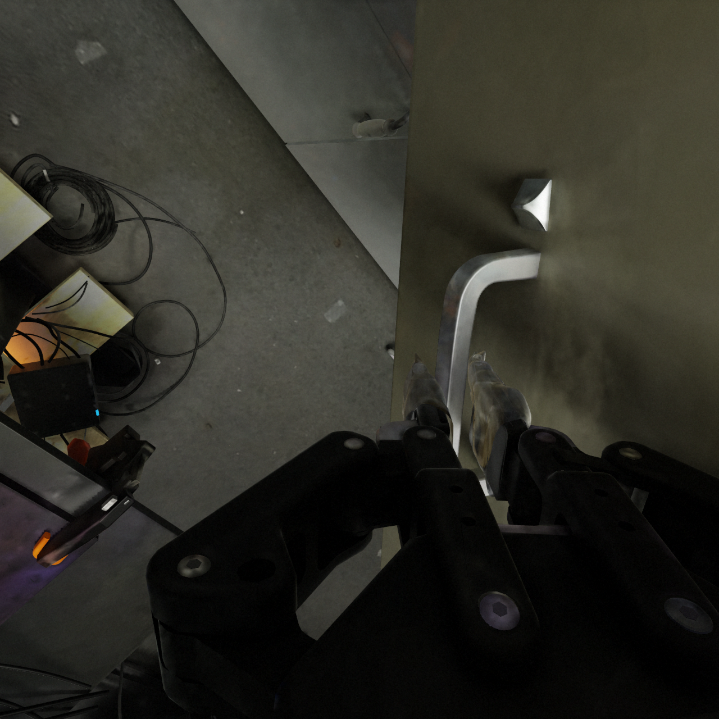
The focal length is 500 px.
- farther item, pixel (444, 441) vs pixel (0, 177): Pixel (0, 177).
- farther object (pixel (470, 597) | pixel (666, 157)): Pixel (666, 157).
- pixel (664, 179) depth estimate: 127 mm.
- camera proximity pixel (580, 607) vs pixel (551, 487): Pixel (580, 607).
